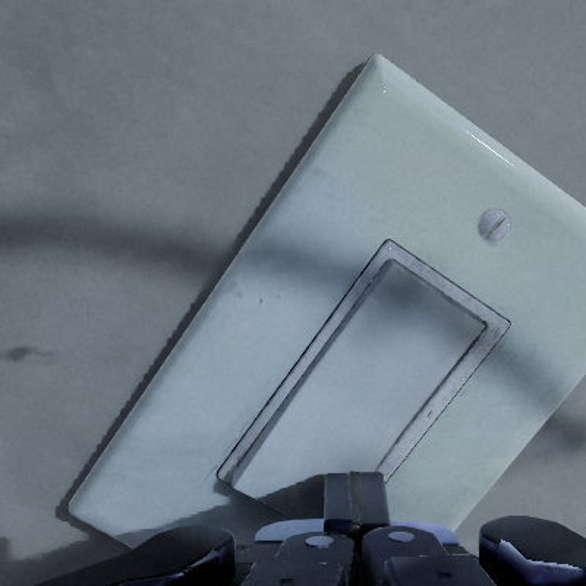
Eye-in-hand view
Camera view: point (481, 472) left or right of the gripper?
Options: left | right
right
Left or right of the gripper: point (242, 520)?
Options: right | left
left
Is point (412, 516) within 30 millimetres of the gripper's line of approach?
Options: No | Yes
Yes
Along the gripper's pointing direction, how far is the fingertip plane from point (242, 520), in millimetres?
6 millimetres
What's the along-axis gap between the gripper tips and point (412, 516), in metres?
0.008 metres
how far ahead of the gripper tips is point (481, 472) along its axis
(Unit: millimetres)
6 millimetres
